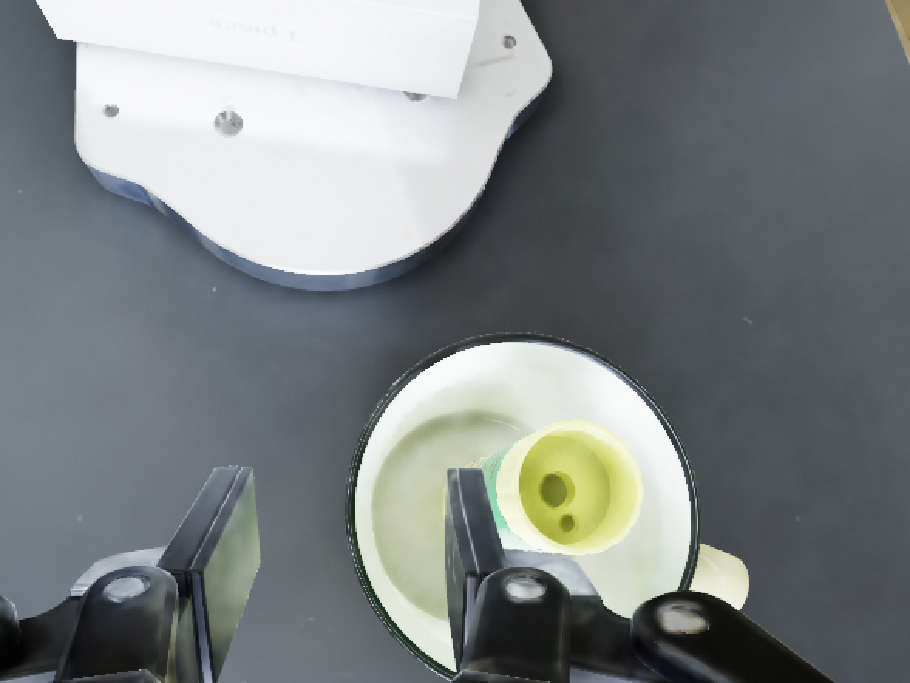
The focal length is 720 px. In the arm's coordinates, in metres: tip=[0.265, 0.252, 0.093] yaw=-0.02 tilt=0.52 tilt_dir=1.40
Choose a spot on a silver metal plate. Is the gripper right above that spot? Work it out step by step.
Silver metal plate: pixel (297, 180)
Where the gripper would land: (348, 517)
Error right in the image ≈ -0.020 m
Error up in the image ≈ 0.128 m
Image right, in the arm's axes = (cos(yaw), sin(yaw)) = (cos(-0.02), sin(-0.02)) = (1.000, -0.020)
Image up, in the arm's axes = (-sin(yaw), cos(yaw)) = (0.020, 1.000)
Move = error right × image right + error up × image up = -0.020 × (1.000, -0.020) + 0.128 × (0.020, 1.000) = (-0.017, 0.128) m
Target = tip + move = (0.265, 0.252) + (-0.017, 0.128) = (0.248, 0.380) m
Distance to move = √((-0.017)² + 0.128²) = 0.129 m
Lined up (within 0.02 m)? 0.129 ≥ 0.02, so no
